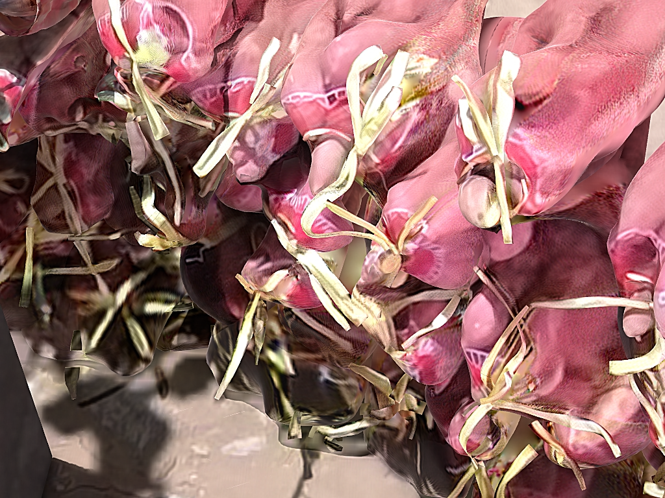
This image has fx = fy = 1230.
What's the range from the camera to the tied bag at (156, 45)? Answer in a sentence.
Answer:
It's roughly 42.4in from the lens.
Which has the larger depth value, point (515, 100) or point (480, 40)? Answer in a sentence.
Answer:
Point (480, 40) is farther.
What's the straight distance from point (480, 40) over to the tied bag at (156, 45)? Answer in a sentence.
Answer:
It's about 12.5in.
Is point (619, 274) or is point (25, 198) the farther one from the camera? Answer in a sentence.
Answer:
Point (25, 198) is deeper.
depth of point (462, 292)
Tell me briefly.
Answer:
Around 46.0in.
what is distance of point (641, 39) to the camera
Answer in a sentence.
Answer:
It's about 41.2in away.
